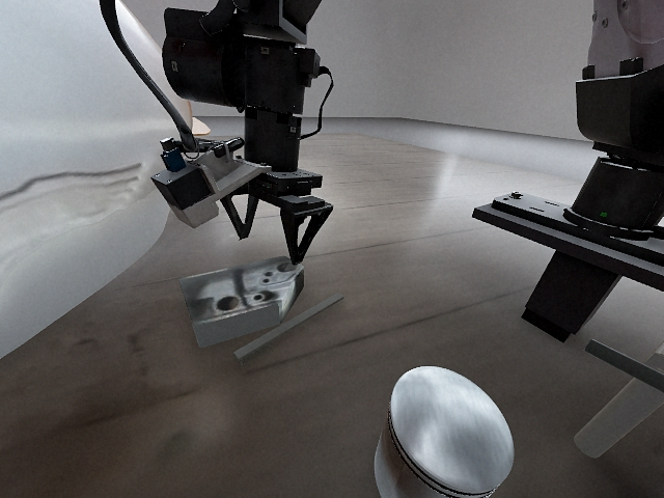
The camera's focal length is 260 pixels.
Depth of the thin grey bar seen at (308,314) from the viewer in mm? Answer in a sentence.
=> The range from the camera to the thin grey bar seen at (308,314) is 297 millimeters.
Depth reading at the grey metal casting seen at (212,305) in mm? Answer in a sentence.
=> The distance from the camera to the grey metal casting seen at (212,305) comes out to 274 millimeters.
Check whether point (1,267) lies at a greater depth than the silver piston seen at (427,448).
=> yes
